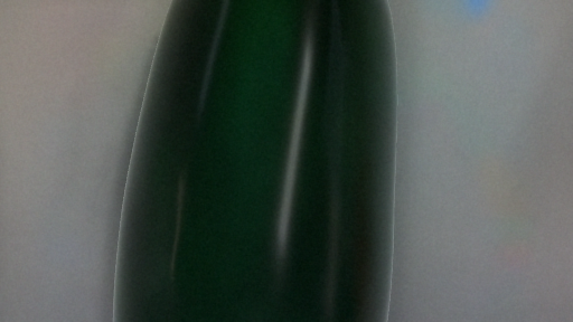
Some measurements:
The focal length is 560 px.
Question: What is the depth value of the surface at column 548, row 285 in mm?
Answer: 117

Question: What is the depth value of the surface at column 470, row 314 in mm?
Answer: 117

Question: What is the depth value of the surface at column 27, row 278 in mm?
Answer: 115

